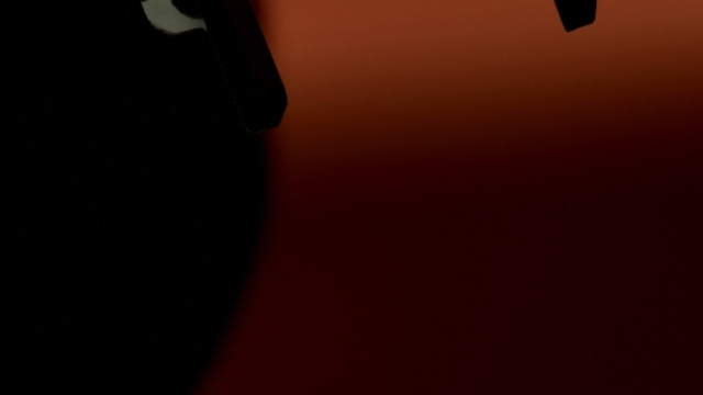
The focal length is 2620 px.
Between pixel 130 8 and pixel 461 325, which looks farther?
pixel 130 8

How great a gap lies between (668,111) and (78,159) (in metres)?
0.33

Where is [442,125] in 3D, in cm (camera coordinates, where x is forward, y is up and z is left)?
(146.3, 4.0, -5.1)

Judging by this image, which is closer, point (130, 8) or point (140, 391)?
point (140, 391)

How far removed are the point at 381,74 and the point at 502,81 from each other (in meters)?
0.07

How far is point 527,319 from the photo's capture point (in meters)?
1.41

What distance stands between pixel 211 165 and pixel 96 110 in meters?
0.07

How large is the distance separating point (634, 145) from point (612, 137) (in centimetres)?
1.3

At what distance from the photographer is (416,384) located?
4.572ft

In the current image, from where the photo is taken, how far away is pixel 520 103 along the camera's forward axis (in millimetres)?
1468

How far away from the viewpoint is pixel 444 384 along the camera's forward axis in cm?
139.3

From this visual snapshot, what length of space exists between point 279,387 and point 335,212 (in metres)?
0.11

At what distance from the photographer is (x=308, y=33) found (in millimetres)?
1492

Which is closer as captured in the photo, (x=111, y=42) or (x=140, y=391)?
(x=140, y=391)

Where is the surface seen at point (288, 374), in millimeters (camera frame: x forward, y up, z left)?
(1398, -95, 34)

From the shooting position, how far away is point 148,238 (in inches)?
56.56

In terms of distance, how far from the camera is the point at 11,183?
1.45 meters

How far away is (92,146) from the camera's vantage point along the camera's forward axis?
1.46 metres

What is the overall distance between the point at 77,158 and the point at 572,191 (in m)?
0.28

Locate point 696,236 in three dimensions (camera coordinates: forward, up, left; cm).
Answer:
(142.8, -2.1, -18.8)

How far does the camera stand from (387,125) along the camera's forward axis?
1.46 meters
